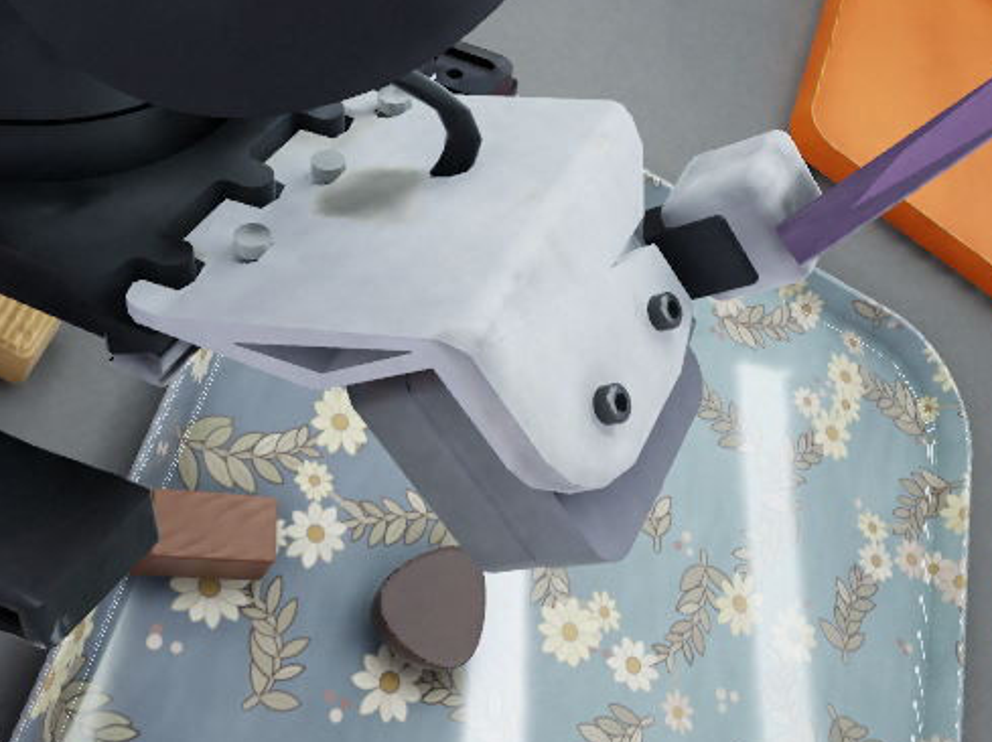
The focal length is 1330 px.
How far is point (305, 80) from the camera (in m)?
0.118
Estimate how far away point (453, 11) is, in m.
0.124
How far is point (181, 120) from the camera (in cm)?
19.4
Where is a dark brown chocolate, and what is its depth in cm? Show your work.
Pixel: (431, 613)
Opposite edges: (396, 569), (476, 649)
Span in pixels = √((476 − 396)² + (649 − 569)²) = 113 px
Physical span ≈ 3.2 cm
Depth = focal length × physical span / span in pixels = 1330 × 3.2 / 113 = 37.7 cm
